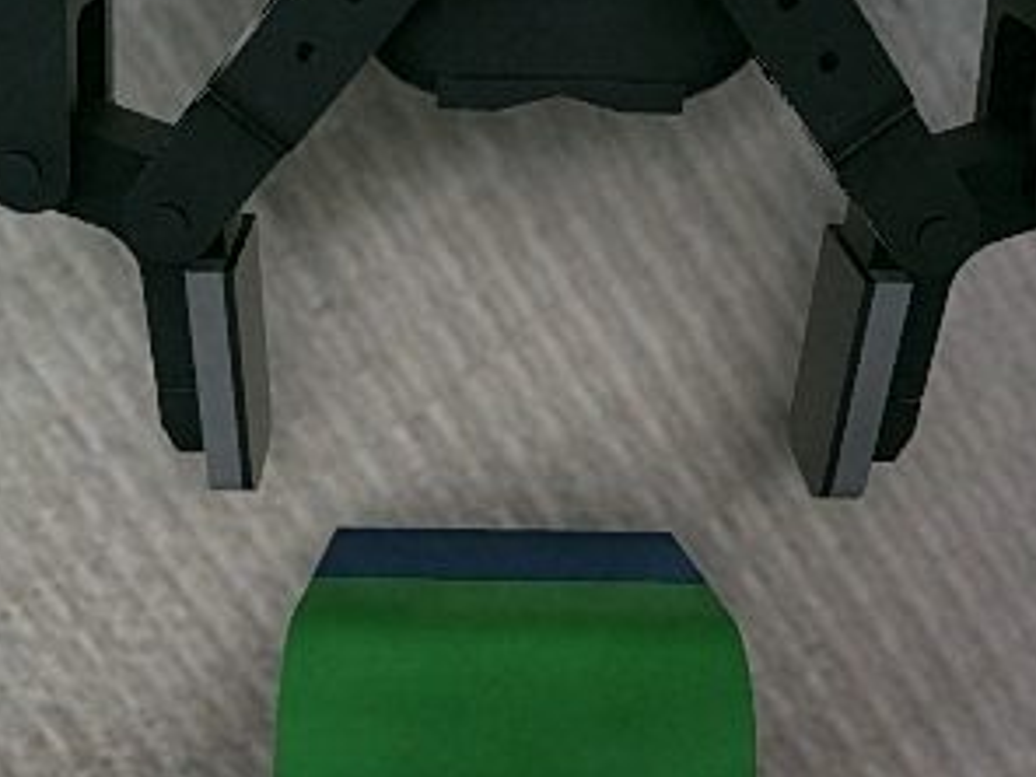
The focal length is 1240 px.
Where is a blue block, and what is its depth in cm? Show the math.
Location: (635, 561)
Edges: (325, 551), (688, 557)
Apparent size = sqrt((688 - 325)**2 + (557 - 551)**2) = 363 px
Real size ~ 6.2 cm
Depth = focal length * real size / apparent size = 1240 * 6.2 / 363 = 21.2 cm
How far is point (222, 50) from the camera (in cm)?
21.6
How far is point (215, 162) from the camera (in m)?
0.158
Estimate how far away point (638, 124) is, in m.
0.219
